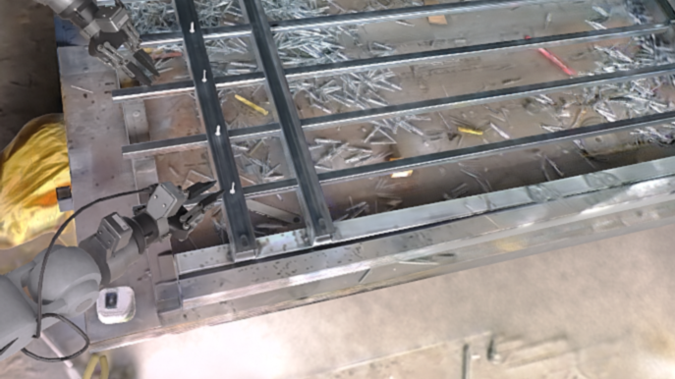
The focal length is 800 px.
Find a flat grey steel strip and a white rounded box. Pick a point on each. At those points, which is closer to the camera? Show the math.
Flat grey steel strip: at (251, 203), depth ≈ 151.1 cm
White rounded box: at (112, 303), depth ≈ 130.7 cm
Comparison: 130.7 < 151.1
Closer to the camera: white rounded box
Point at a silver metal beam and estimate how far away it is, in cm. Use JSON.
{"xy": [454, 209], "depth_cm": 154.7}
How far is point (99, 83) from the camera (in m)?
1.599
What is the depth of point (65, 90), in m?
1.574
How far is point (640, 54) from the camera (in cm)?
196.7
